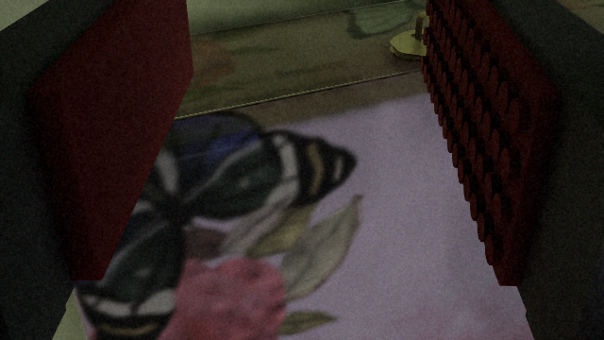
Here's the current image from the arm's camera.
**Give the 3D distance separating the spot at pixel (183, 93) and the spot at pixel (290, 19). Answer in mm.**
141

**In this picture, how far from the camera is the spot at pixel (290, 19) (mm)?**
237

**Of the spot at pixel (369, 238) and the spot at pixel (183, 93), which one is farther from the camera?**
spot at pixel (369, 238)

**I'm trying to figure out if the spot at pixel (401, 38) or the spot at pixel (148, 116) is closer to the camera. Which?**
spot at pixel (148, 116)

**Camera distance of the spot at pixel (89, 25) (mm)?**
69

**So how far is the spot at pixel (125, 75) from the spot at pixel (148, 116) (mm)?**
11

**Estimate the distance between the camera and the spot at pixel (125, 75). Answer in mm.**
72

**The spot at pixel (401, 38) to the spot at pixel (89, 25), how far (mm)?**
151

